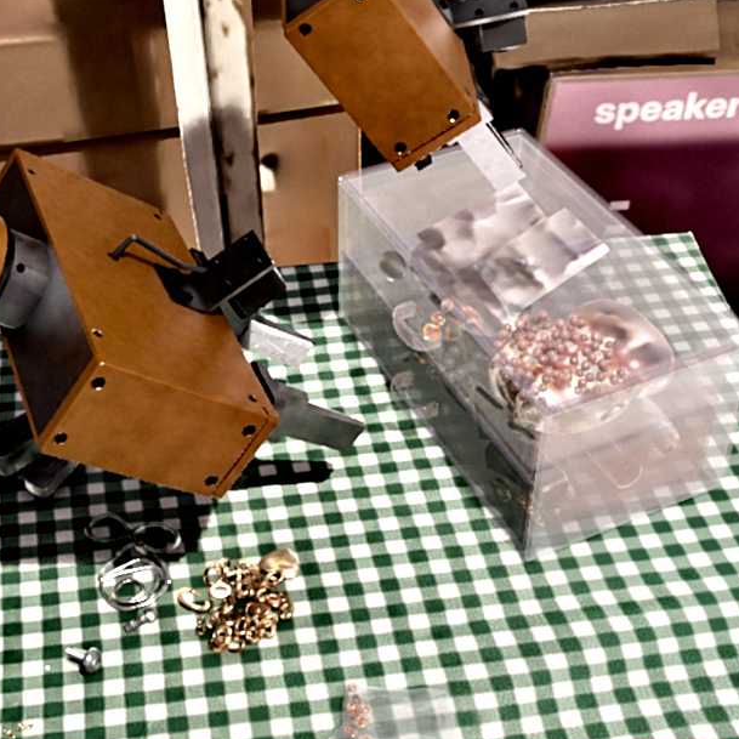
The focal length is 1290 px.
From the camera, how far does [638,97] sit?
1.097 metres

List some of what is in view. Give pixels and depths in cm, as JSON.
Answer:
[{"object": "coiled silver cord", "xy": [118, 569], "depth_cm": 58.0}, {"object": "small clear plastic bag", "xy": [401, 733], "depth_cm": 51.5}, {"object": "clear plastic box", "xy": [450, 274], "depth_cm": 59.9}]

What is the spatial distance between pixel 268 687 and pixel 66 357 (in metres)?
0.169

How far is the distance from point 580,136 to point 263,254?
0.646 m

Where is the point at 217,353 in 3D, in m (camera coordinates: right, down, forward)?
(-0.060, -0.006, 0.511)

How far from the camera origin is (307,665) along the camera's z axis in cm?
54.6

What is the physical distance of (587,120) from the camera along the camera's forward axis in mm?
1110

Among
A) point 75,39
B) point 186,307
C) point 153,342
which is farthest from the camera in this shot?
point 75,39

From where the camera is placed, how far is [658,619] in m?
0.566

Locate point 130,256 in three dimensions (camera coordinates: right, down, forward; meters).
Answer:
(-0.100, -0.047, 0.534)

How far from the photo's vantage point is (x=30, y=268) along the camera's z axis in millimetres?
488

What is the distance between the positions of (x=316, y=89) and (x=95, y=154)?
0.211m

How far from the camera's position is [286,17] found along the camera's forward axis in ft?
1.693

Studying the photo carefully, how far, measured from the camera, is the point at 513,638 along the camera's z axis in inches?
21.94

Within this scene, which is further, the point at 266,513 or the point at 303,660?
the point at 266,513

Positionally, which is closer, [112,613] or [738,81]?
[112,613]

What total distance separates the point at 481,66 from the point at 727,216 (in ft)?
0.938

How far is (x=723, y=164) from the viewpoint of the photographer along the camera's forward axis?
45.66 inches
